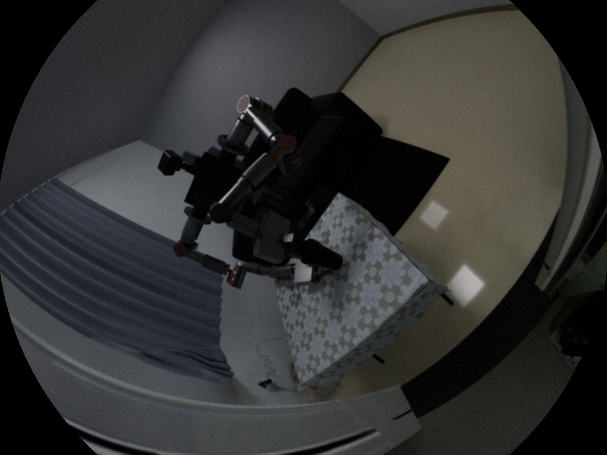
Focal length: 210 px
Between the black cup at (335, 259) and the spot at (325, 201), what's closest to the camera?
the black cup at (335, 259)
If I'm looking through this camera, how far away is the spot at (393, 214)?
132.4 cm
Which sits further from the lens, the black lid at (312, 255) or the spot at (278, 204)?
the spot at (278, 204)
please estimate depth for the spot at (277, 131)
69.8 cm
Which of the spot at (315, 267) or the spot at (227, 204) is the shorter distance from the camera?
the spot at (227, 204)
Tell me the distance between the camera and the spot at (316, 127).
194.8 cm
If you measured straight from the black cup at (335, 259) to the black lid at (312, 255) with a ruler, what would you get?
10.1 cm
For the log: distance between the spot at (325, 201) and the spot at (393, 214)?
46.8 cm
